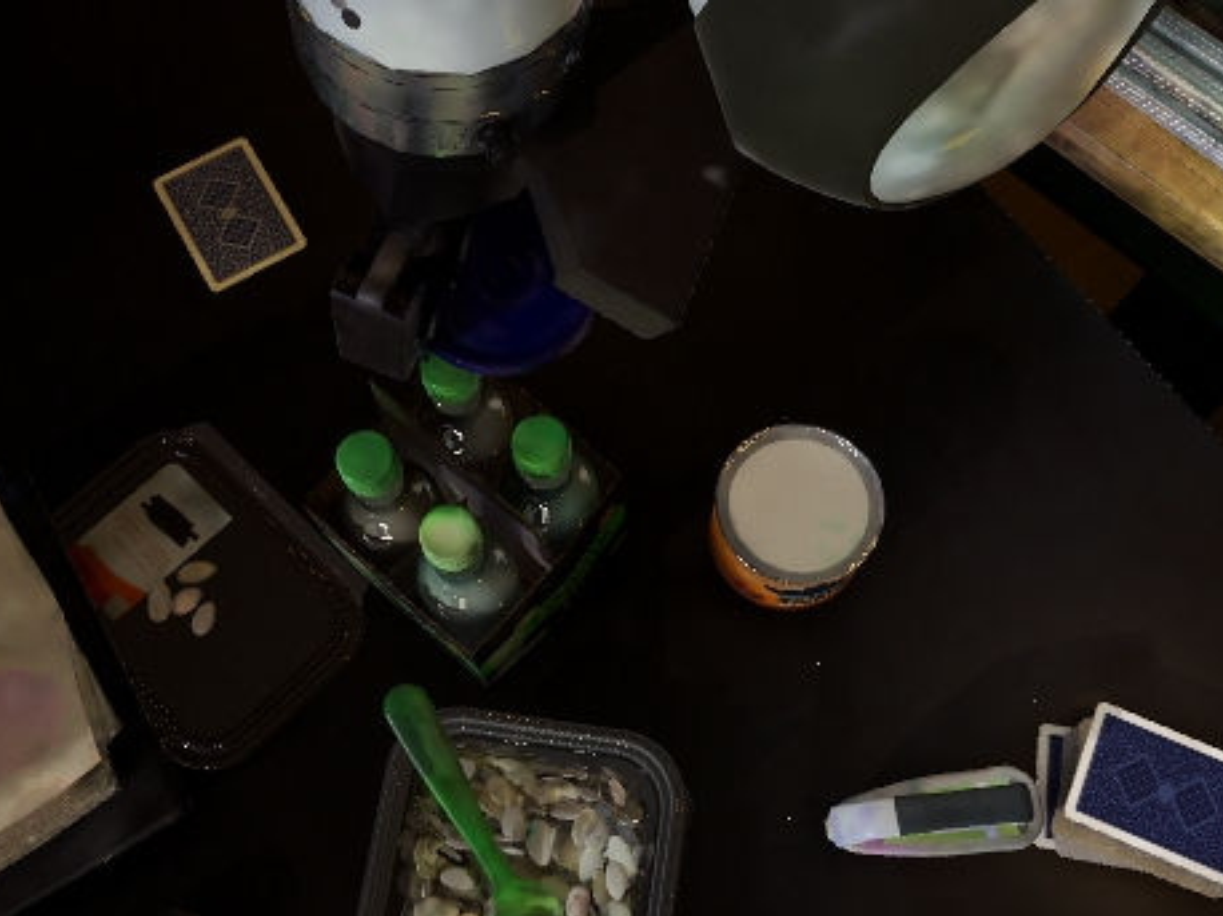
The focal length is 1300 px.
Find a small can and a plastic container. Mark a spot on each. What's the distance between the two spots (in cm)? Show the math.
Small can: at (815, 591), depth ≈ 67.2 cm
Plastic container: at (524, 735), depth ≈ 62.9 cm
Gap in the image plane ≈ 16.2 cm
Depth gap = 67.2 − 62.9 = 4.3 cm
Distance = √(gap in the image plane² + depth gap²) = √(16.2² + 4.3²) = 16.8 cm
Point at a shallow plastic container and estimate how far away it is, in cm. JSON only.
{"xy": [273, 639], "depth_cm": 70.2}
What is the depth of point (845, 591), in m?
0.712
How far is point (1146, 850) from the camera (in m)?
0.648
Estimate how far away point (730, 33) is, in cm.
28.7
